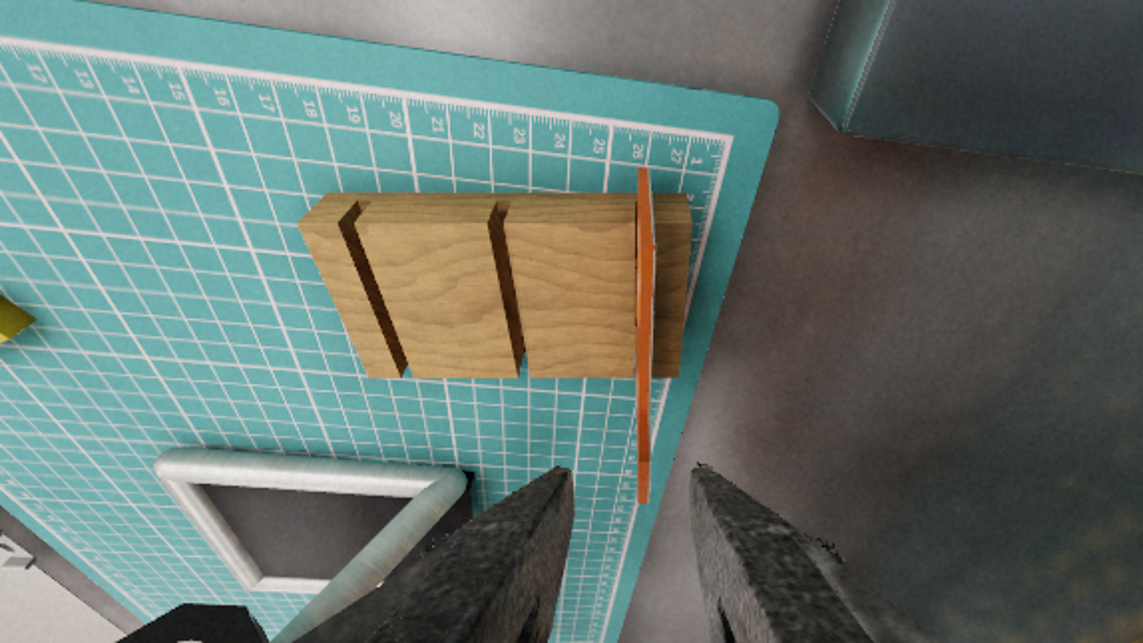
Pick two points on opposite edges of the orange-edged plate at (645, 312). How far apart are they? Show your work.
Actual size ≈ 8.3 cm
Endpoints: (643, 503), (647, 167)
Size in the image = √((647 - 643)² + (503 - 167)²) = 336 px
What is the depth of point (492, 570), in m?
0.059
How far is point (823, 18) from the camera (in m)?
0.115
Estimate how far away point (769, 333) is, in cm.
17.5
